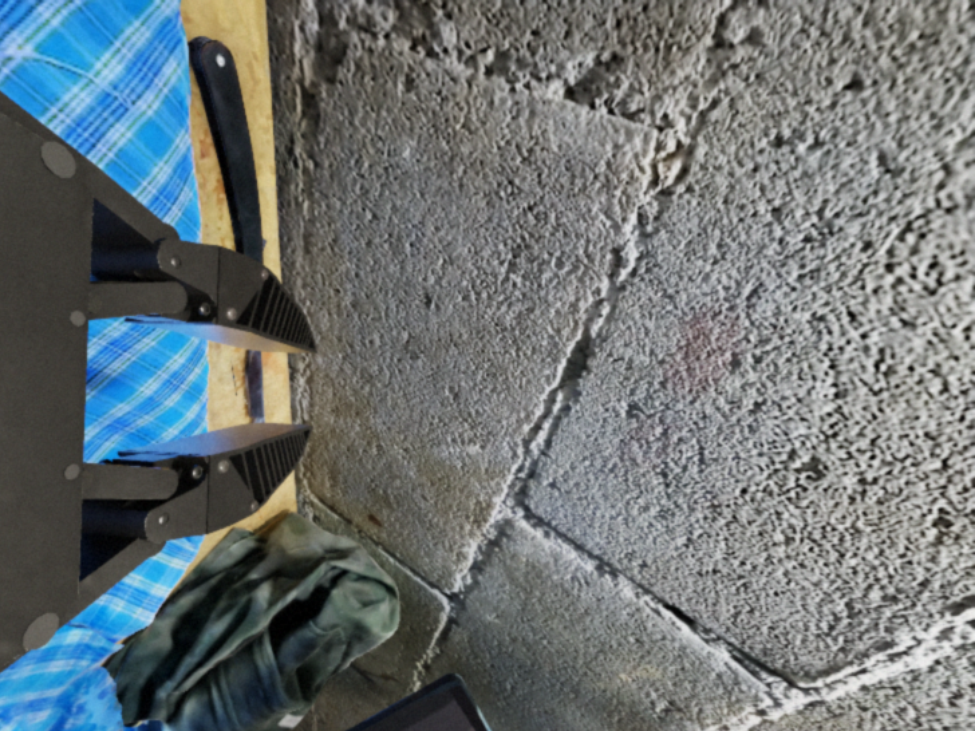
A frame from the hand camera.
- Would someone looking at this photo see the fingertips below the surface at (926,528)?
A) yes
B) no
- B)
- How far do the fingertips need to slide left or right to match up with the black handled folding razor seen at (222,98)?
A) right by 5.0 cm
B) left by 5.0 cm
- B)
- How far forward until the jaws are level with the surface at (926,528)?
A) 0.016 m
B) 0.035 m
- B)
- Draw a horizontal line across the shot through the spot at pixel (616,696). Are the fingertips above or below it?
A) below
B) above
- B)
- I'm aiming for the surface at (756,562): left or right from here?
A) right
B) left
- A)
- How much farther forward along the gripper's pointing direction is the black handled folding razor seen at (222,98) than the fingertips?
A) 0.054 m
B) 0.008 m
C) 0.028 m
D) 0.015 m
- C)
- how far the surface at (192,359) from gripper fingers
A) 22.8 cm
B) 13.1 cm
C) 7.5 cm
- B)
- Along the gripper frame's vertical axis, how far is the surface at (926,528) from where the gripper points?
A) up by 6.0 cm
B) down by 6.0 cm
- B)
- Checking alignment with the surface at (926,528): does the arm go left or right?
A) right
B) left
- A)
